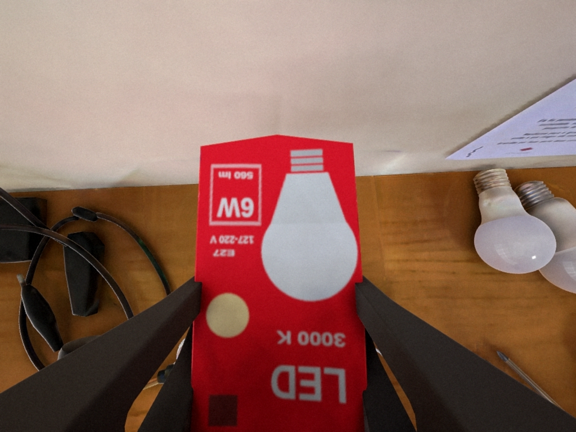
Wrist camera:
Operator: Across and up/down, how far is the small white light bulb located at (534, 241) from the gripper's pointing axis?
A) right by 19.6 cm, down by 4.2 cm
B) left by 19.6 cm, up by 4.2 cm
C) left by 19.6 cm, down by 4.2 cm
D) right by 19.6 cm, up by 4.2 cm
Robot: A
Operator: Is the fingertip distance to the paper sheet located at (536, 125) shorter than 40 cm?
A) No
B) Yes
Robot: B
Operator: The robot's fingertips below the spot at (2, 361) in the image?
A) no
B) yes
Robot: A
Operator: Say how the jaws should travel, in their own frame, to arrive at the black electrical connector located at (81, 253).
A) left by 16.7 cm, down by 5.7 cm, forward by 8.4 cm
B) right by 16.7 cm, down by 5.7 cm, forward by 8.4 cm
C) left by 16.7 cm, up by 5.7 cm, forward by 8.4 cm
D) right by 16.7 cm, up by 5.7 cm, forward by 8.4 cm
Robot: A
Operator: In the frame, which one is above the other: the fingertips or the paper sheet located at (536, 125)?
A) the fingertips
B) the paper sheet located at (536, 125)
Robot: B
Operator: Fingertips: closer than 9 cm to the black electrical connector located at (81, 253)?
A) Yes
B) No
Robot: B
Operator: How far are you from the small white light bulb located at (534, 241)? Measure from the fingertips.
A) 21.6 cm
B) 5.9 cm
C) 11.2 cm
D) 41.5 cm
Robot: A
